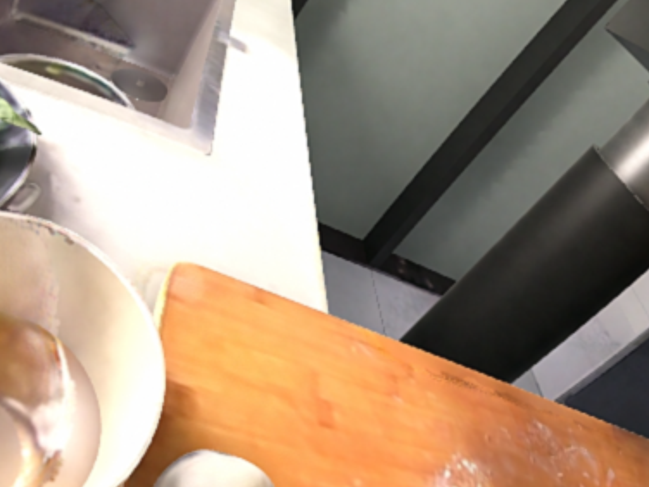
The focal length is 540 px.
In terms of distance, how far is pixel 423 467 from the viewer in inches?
11.46

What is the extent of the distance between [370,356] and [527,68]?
1505 mm

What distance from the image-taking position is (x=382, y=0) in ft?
4.936

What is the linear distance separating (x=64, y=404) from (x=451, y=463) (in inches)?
8.83

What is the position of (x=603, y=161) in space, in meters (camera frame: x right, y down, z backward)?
(0.305, -0.101, -0.545)

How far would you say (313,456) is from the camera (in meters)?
0.257

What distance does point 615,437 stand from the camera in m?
0.444

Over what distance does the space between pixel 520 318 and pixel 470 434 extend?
31.6 centimetres

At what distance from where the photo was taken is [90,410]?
211 millimetres

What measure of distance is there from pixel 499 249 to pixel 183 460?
0.540 m

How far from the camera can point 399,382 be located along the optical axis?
33.5cm

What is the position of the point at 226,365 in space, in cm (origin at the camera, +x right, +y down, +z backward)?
(-5.1, 6.2, -27.3)

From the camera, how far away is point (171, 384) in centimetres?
24.6

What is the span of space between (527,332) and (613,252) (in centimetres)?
14.7

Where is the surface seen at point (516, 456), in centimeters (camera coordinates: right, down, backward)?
(13.6, 14.8, -34.3)

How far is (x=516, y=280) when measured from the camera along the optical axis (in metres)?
0.613

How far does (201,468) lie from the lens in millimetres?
191
